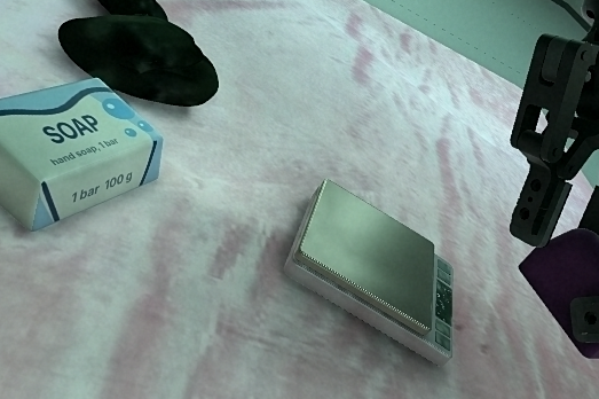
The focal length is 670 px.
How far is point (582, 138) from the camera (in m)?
0.337
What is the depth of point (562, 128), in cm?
32.4
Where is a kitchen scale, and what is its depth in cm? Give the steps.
Position in the image: (367, 255)
Edges: (301, 223), (452, 314)
Apparent size = sqrt((452 - 301)^2 + (314 - 223)^2) = 176 px
Real size: about 11.9 cm
Depth = focal length * real size / apparent size = 670 * 11.9 / 176 = 45.3 cm
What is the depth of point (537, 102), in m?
0.328
